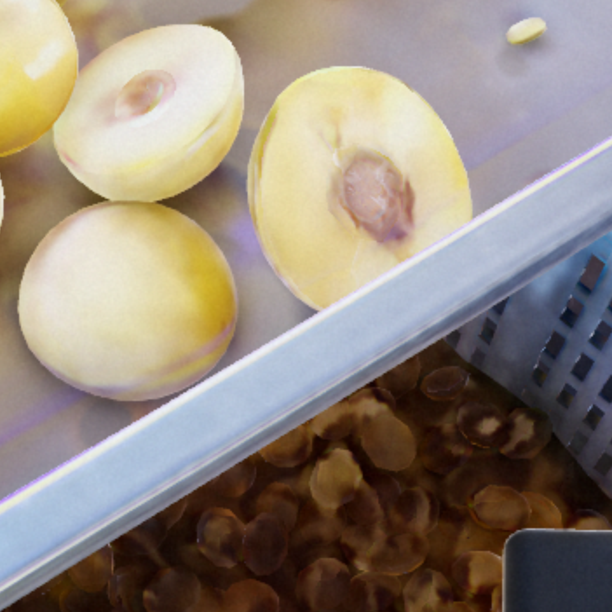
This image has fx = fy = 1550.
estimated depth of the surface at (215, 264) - 48.2cm
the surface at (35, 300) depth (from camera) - 47.4cm
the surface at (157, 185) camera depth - 48.4cm
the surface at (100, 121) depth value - 49.7cm
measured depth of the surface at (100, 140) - 49.2cm
